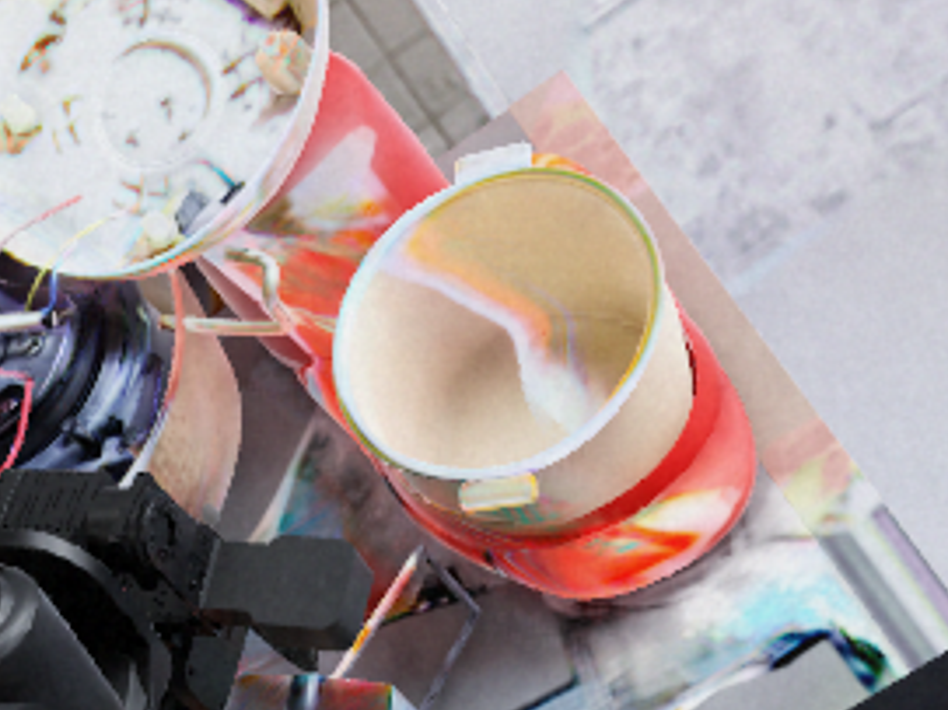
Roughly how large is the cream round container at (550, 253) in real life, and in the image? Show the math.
True span ~ 20.1 cm
Edges: (395, 222), (646, 473)
Span in the image = sqrt((646 - 395)**2 + (473 - 222)**2) = 355 px
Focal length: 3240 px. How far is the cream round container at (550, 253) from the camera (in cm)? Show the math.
Depth = focal length * true span / span in the image = 3240 * 20.1 / 355 = 183.4 cm
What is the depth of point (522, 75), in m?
3.253
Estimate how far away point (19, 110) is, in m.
1.893
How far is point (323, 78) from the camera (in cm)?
177.1
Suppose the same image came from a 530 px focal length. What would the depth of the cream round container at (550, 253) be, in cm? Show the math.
Depth = focal length * true span / span in the image = 530 * 20.1 / 355 = 30.0 cm
